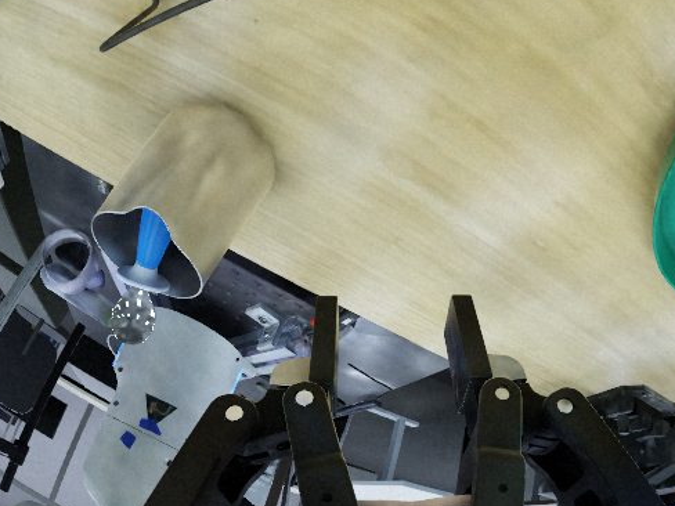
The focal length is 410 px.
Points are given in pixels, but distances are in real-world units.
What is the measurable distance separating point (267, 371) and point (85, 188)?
0.319m

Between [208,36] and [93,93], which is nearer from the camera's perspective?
[208,36]

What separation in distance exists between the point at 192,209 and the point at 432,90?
0.402 feet

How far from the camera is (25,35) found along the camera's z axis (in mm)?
195

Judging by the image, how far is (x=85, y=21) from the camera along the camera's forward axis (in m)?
0.182

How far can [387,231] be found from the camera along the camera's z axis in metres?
0.255

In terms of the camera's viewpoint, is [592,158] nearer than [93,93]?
Yes

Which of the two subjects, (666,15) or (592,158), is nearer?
(666,15)

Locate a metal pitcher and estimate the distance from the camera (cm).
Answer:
(219, 187), 19.4 cm

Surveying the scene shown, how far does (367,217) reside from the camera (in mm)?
251

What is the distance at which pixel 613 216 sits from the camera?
0.189 metres

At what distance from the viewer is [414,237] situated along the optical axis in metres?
0.252

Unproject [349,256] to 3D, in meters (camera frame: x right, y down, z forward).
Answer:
(0.008, 0.002, 0.286)

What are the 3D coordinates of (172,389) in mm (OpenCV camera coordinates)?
(-180, 145, 399)

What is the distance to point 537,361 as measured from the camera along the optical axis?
0.327m

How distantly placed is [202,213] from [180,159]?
0.028m

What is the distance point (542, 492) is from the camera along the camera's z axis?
0.282 m

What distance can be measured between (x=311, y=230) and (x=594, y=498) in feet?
0.744
